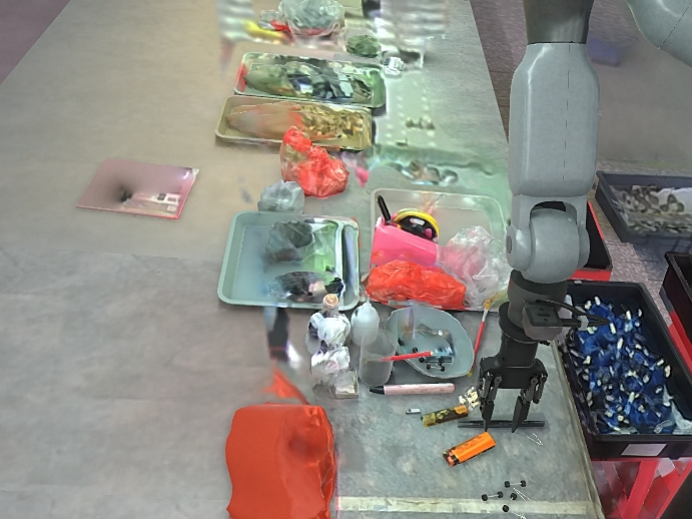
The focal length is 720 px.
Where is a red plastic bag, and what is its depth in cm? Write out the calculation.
Location: (287, 448)
Edge pixels: (226, 460), (336, 460)
Size in the image = 336 - 226 = 110 px
Real size ≈ 15.2 cm
Depth = focal length × real size / size in the image = 720 × 15.2 / 110 = 99.5 cm
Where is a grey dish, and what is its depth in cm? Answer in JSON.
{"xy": [408, 321], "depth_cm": 125.2}
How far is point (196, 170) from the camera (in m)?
1.532
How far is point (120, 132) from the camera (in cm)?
162.0
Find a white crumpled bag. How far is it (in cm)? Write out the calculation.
Location: (330, 350)
Edge pixels: (327, 310), (327, 385)
Size in the image = 385 - 310 = 75 px
Real size ≈ 12.0 cm
Depth = focal length × real size / size in the image = 720 × 12.0 / 75 = 115.2 cm
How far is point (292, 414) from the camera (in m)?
1.030
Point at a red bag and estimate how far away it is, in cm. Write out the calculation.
Location: (316, 174)
Edge pixels: (281, 144), (339, 194)
Size in the image = √((339 - 281)² + (194 - 144)²) = 77 px
Real size ≈ 15.9 cm
Depth = focal length × real size / size in the image = 720 × 15.9 / 77 = 148.7 cm
